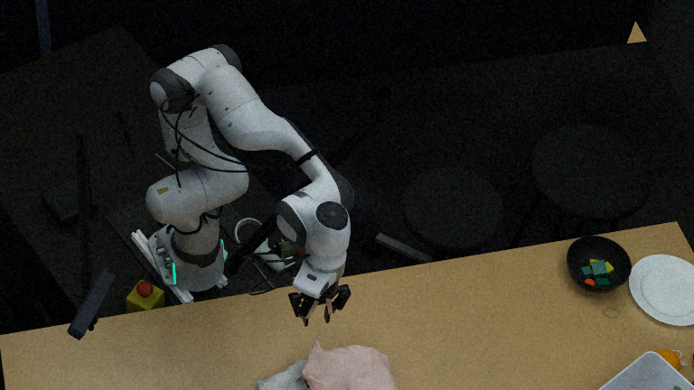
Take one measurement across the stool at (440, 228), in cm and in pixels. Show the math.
True span ~ 28.5 cm
Edge pixels: (402, 199), (470, 251)
Span in the image = sqrt((470 - 402)**2 + (251 - 199)**2) = 86 px
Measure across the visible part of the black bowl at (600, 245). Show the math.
True span ~ 17.6 cm
Edge pixels: (566, 264), (631, 264)
Span in the image = 631 - 566 = 65 px
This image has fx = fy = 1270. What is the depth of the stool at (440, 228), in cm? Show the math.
Depth = focal length * true span / span in the image = 1270 * 28.5 / 86 = 420.9 cm
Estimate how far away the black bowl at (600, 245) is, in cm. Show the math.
Depth = focal length * true span / span in the image = 1270 * 17.6 / 65 = 343.9 cm
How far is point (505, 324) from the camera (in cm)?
323.8
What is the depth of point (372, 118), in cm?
314.2
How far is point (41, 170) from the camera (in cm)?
349.8
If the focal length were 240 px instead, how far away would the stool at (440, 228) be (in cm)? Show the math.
Depth = focal length * true span / span in the image = 240 * 28.5 / 86 = 79.5 cm
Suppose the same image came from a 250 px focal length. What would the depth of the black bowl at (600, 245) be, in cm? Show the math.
Depth = focal length * true span / span in the image = 250 * 17.6 / 65 = 67.7 cm
